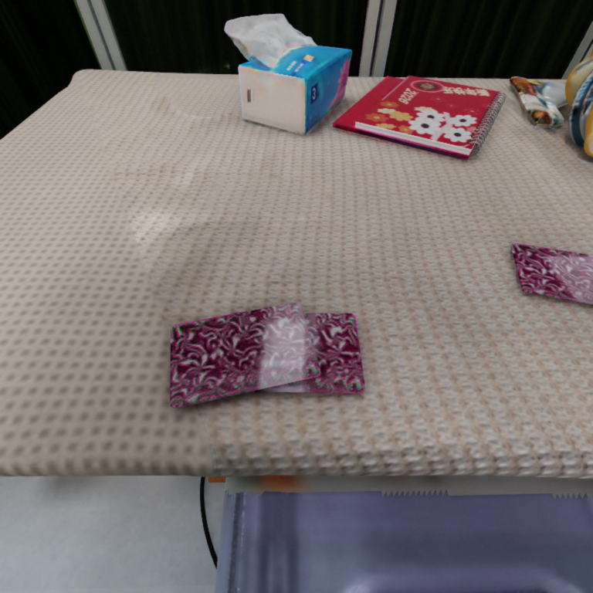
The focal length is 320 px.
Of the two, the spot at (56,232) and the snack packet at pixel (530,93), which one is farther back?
the snack packet at pixel (530,93)
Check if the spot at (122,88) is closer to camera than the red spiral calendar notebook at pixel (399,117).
no
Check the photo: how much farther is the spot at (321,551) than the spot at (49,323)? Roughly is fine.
0.20 m
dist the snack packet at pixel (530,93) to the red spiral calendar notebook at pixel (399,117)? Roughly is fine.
0.22 m
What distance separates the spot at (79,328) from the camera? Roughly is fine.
0.22 m
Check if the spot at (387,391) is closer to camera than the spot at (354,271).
yes
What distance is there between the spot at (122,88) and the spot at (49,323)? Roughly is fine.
0.45 m
